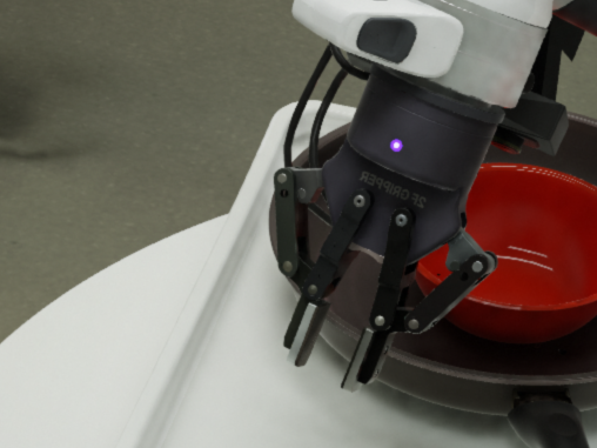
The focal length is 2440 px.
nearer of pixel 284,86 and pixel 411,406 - pixel 411,406
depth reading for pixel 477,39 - 1.28 m
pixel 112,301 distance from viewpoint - 1.61 m
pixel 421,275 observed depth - 1.56 m
